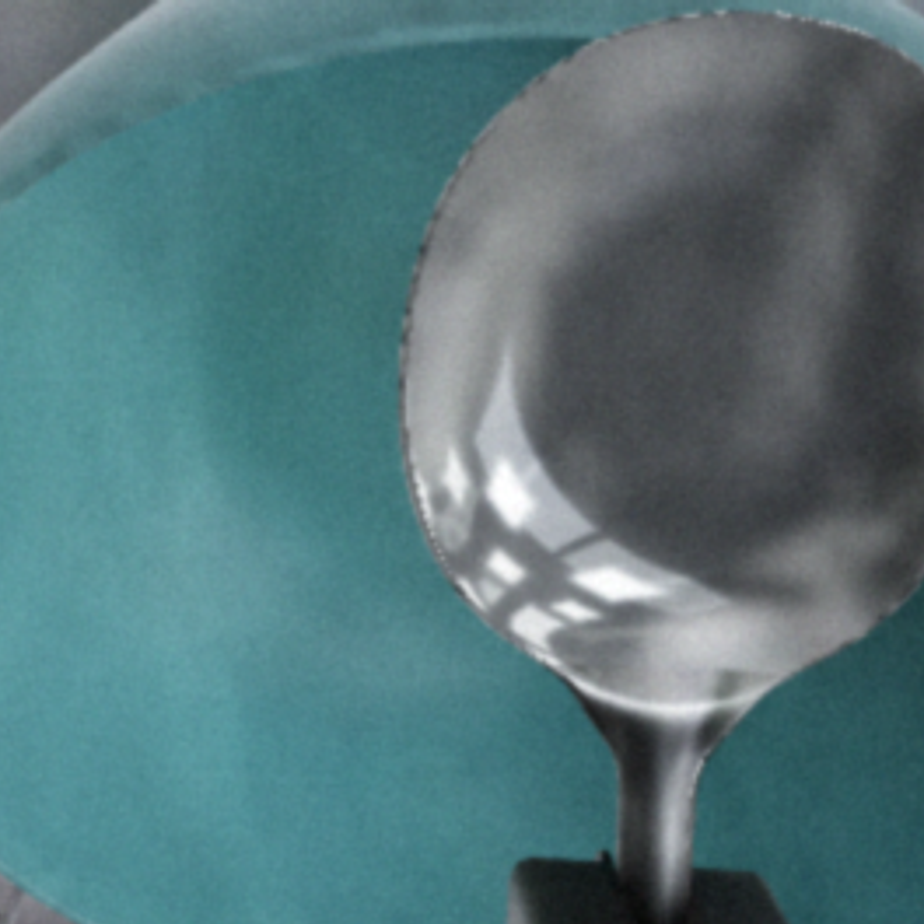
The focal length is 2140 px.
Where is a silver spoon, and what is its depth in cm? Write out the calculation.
Pixel: (743, 232)
Edge pixels: (402, 317), (902, 601)
Span in the image = sqrt((902 - 402)^2 + (601 - 317)^2) = 575 px
Physical span ≈ 4.3 cm
Distance = focal length * physical span / span in the image = 2140 * 4.3 / 575 = 16.0 cm
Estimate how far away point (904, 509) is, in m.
0.155
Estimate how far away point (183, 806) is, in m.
0.325
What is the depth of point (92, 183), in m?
0.284
